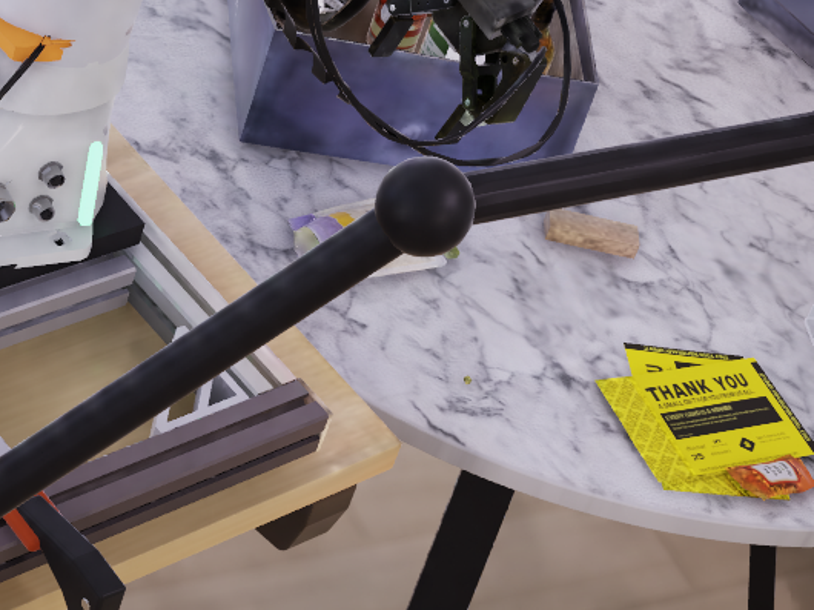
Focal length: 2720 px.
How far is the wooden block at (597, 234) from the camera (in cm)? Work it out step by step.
True span ≈ 7.8 cm
Edge pixels: (543, 222), (638, 243)
Apparent span = √((638 − 543)² + (243 − 222)²) = 97 px
Depth = focal length × true span / apparent span = 2720 × 7.8 / 97 = 218.7 cm
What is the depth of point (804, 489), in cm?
202.9
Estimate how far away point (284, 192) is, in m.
2.134
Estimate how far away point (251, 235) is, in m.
2.086
